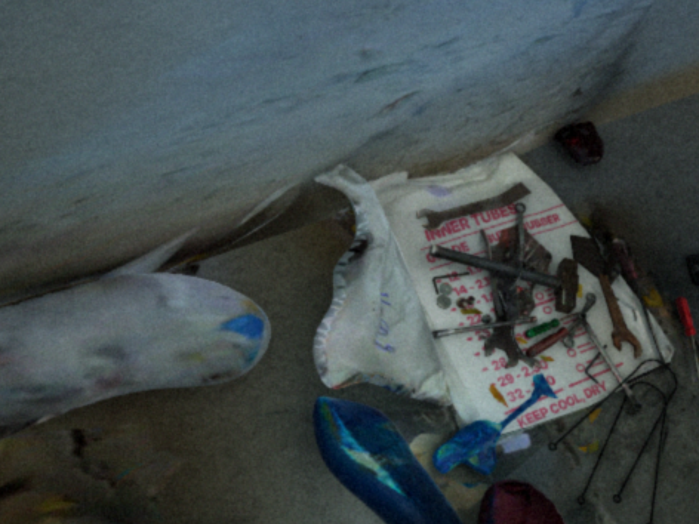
Less than 0.8 m between the lens and the white sack near 459,237? Nope
depth check: the surface at 64,409 vs the surface at 601,387, which is farther The surface at 601,387
Depth-wise, the surface at 77,342 or the surface at 482,372: which comes first? The surface at 77,342
I want to know how far the surface at 482,355 is from the camera. 1.42 m
In this picture, how far from the camera is the surface at 381,515? 1.17 m
Is the surface at 628,351 at less than 0.82 m from the camera? Nope
